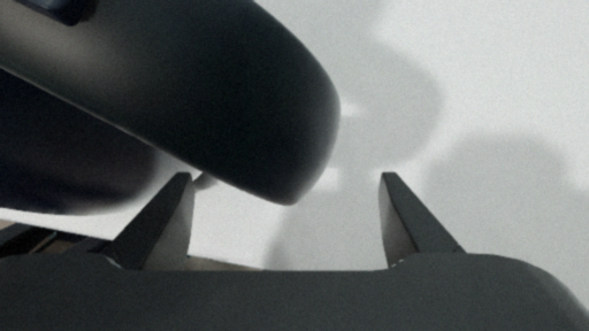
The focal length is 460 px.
point [448, 179] forward separation from the jaw tips along the approach axis = 10.1 centimeters.
finger-to-point [220, 220] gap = 14.5 centimeters.
end effector tip to point [61, 137] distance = 6.9 centimeters.
point [448, 179] lateral offset from the fingertips = 9.6 centimeters to the right.
